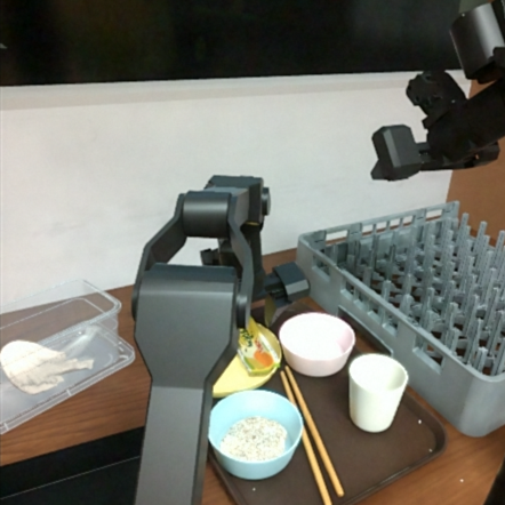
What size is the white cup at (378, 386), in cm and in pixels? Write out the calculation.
Real span ≈ 10.2 cm
Opposite edges: (378, 355), (378, 431)
Span in pixels = 431 − 355 = 76 px
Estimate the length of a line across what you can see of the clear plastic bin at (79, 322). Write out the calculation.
Real span ≈ 15.7 cm
Opposite edges: (24, 296), (72, 385)
Span in pixels = √((72 − 24)² + (385 − 296)²) = 101 px
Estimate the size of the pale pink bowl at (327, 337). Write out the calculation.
Real span ≈ 11.7 cm
Opposite edges: (282, 345), (353, 345)
Span in pixels = 353 − 282 = 71 px
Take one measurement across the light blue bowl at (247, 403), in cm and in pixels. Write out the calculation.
Real span ≈ 11.8 cm
Opposite edges: (255, 390), (255, 478)
Span in pixels = 478 − 390 = 88 px
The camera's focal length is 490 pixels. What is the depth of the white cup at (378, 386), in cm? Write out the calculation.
Distance from the camera = focal length × real span ÷ span in pixels = 490 × 10.2 ÷ 76 = 65.8 cm
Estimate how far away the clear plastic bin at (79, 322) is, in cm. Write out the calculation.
Distance from the camera = focal length × real span ÷ span in pixels = 490 × 15.7 ÷ 101 = 76.2 cm
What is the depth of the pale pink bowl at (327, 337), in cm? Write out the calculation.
Distance from the camera = focal length × real span ÷ span in pixels = 490 × 11.7 ÷ 71 = 80.7 cm
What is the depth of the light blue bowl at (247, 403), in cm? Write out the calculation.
Distance from the camera = focal length × real span ÷ span in pixels = 490 × 11.8 ÷ 88 = 65.7 cm
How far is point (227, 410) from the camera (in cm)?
65.2
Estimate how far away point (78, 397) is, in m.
0.710
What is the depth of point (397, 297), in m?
0.946
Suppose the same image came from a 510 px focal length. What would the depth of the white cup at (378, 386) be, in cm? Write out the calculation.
Distance from the camera = focal length × real span ÷ span in pixels = 510 × 10.2 ÷ 76 = 68.4 cm
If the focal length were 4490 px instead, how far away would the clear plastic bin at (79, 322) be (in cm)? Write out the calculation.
Distance from the camera = focal length × real span ÷ span in pixels = 4490 × 15.7 ÷ 101 = 698.0 cm
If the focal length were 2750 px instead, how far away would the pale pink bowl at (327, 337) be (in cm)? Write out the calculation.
Distance from the camera = focal length × real span ÷ span in pixels = 2750 × 11.7 ÷ 71 = 453.2 cm
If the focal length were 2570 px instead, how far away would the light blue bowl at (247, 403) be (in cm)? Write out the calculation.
Distance from the camera = focal length × real span ÷ span in pixels = 2570 × 11.8 ÷ 88 = 344.6 cm
